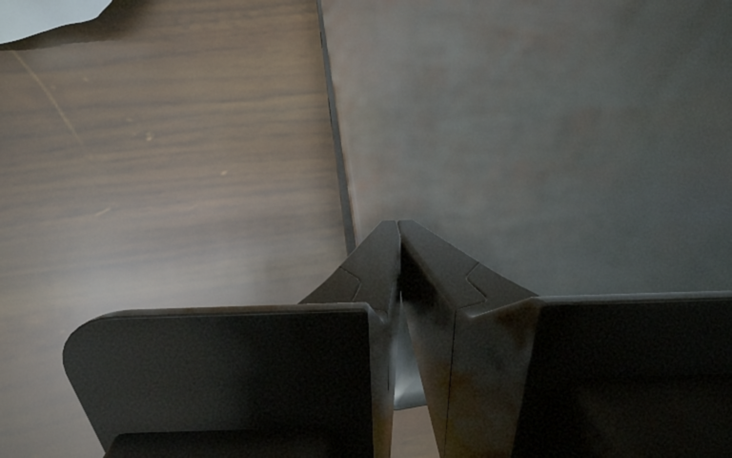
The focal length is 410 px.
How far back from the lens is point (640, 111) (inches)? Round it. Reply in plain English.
The range from the camera to point (640, 111) is 6 inches.
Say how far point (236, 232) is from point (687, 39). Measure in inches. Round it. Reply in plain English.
Measured point to point, point (236, 232) and point (687, 39) are 8 inches apart.
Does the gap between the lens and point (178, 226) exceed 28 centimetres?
No
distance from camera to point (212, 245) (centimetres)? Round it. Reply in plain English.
From the viewpoint of this photo, point (212, 245) is 18 centimetres away.
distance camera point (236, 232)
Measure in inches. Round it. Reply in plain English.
Seen from the camera, point (236, 232) lies at a depth of 7 inches.
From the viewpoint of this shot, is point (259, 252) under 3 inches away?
No
